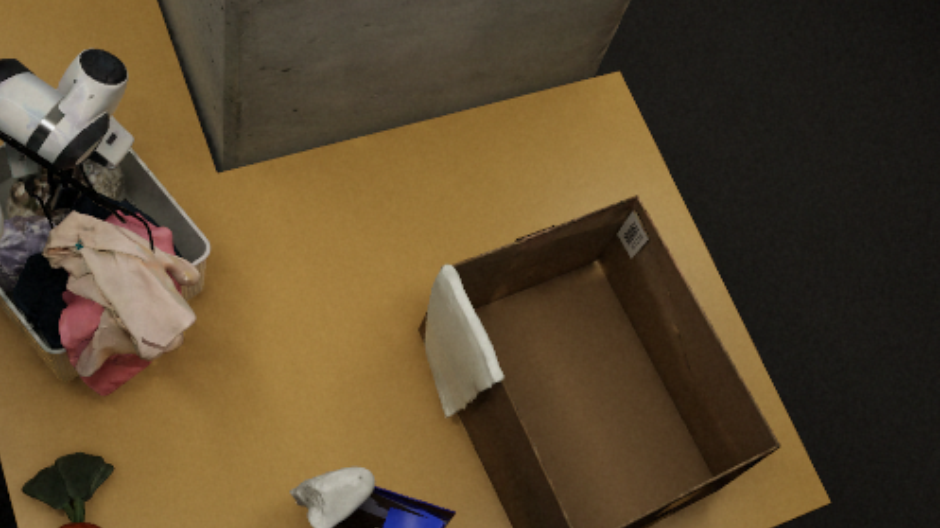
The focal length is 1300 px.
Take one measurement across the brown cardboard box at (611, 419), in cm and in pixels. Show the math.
True size ≈ 48.7 cm
Edges: (521, 236), (661, 518)
Size in pixels = √((661 − 521)² + (518 − 236)²) = 315 px
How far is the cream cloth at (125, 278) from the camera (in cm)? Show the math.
True size ≈ 21.0 cm
Edges: (109, 223), (150, 361)
Size in pixels = √((150 − 109)² + (361 − 223)²) = 144 px
Distance from the camera = focal length × true size ÷ size in pixels = 1300 × 21.0 ÷ 144 = 189.6 cm
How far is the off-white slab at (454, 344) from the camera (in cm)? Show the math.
True size ≈ 18.3 cm
Edges: (433, 287), (475, 397)
Size in pixels = √((475 − 433)² + (397 − 287)²) = 118 px
Distance from the camera = focal length × true size ÷ size in pixels = 1300 × 18.3 ÷ 118 = 201.6 cm
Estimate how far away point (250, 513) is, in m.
2.028
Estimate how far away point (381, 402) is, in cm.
215.9
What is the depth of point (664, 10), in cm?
364.3
